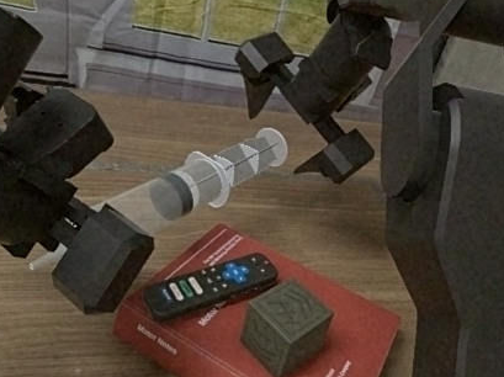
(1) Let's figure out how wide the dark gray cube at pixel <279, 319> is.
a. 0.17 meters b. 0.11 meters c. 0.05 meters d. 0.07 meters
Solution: d.
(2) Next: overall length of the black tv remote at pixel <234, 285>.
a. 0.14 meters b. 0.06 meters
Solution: a.
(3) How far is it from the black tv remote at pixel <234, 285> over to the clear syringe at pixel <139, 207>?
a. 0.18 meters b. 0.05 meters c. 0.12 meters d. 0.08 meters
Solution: c.
